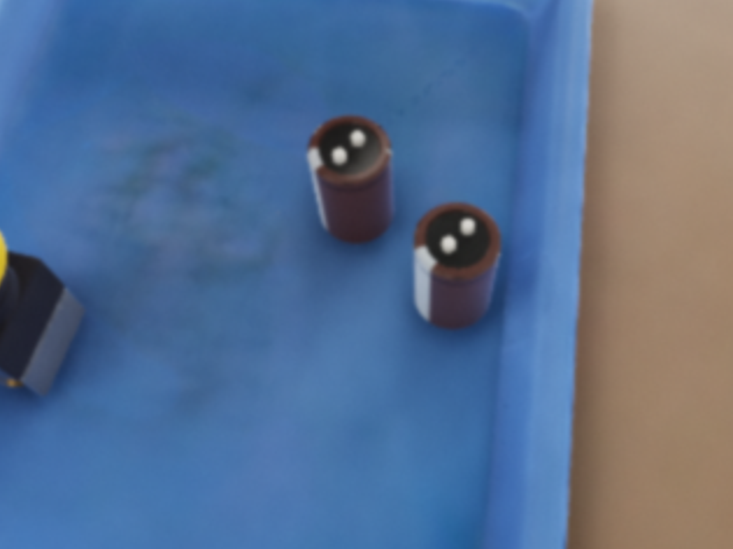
Query: depth of the point at x=143, y=343
(Unit: centimetres) Use a full sentence.
Result: Measured from the camera, the point at x=143, y=343 is 32.0 cm away.
Query: I'd like the distance from the camera to the point at x=440, y=475. (Unit: centimetres) Use a full sentence.
Result: The camera sees the point at x=440, y=475 at a depth of 29.2 cm.
Query: Give an estimate of the distance between the point at x=143, y=343 and the point at x=471, y=457. (Unit: centimetres) Use a full sentence.
Result: In the real scene, the point at x=143, y=343 and the point at x=471, y=457 are separated by 12.9 cm, point to point.
